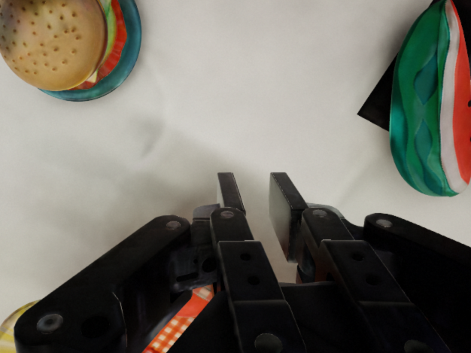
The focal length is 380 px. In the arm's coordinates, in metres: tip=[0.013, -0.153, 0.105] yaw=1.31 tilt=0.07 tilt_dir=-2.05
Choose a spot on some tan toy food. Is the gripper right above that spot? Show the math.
Tan toy food: at (41, 21)
Going straight down, the gripper lands at: (235, 126)
Gap right in the image ≈ -0.114 m
Gap up in the image ≈ 0.076 m
Image right, in the arm's axes = (cos(yaw), sin(yaw)) = (cos(1.31), sin(1.31)) = (0.258, 0.966)
Image up, in the arm's axes = (-sin(yaw), cos(yaw)) = (-0.966, 0.258)
Move = gap right · image right + gap up · image up = -0.114 · (0.258, 0.966) + 0.076 · (-0.966, 0.258) = (-0.103, -0.091) m
Target = tip + move = (0.013, -0.153) + (-0.103, -0.091) = (-0.090, -0.244) m
Length of the move = √((-0.103)² + (-0.091)²) = 0.137 m
Lined up (within 0.02 m)? 0.137 ≥ 0.02, so no
